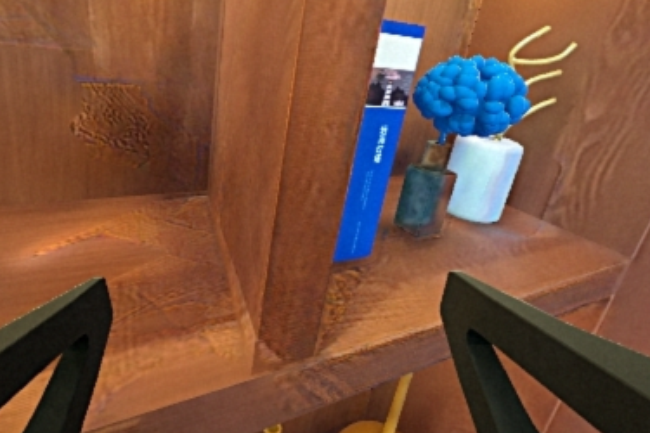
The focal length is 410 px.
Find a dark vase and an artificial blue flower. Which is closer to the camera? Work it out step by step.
Dark vase: at (418, 187), depth ≈ 44.3 cm
Artificial blue flower: at (482, 108), depth ≈ 36.5 cm
Comparison: 36.5 < 44.3
Answer: artificial blue flower
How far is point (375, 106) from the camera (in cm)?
33.7
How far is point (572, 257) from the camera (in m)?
0.464
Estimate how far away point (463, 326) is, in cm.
9.8
